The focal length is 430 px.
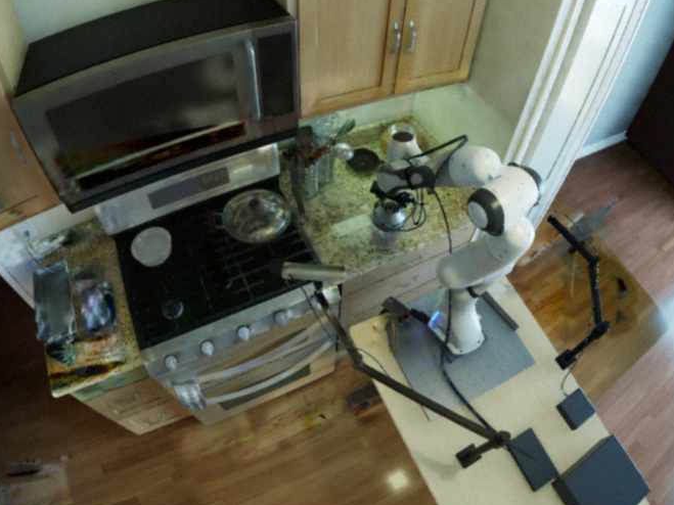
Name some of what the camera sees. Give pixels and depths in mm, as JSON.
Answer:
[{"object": "cabinet door", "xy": [337, 59], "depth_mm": 1250}, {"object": "black cooktop", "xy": [139, 336], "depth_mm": 1408}, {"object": "microwave door", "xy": [107, 111], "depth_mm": 936}, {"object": "drawer", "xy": [141, 393], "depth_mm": 1615}, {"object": "oven door", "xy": [293, 368], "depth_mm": 1779}, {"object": "round shallow disc", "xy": [148, 240], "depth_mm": 1635}]

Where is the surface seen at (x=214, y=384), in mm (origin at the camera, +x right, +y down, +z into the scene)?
(-513, 552, 1683)

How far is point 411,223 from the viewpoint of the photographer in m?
1.777

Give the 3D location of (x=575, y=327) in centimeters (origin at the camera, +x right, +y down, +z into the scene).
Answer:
(156.1, 50.6, 249.1)

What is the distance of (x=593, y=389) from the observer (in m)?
2.235

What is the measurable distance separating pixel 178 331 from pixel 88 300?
0.410 metres

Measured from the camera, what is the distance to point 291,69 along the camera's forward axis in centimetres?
111.2

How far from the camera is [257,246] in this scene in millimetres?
1646

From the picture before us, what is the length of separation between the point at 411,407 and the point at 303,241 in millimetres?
750

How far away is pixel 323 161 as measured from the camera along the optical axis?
70.12 inches

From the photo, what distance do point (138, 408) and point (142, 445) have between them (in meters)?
0.507

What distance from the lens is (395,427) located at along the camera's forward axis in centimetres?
214.2

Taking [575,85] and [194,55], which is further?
[575,85]

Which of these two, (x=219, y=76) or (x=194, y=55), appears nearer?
(x=194, y=55)

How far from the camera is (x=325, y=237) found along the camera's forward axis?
67.71 inches

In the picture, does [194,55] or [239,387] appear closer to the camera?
[194,55]

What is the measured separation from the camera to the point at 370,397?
84.77 inches

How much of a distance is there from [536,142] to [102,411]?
6.949ft
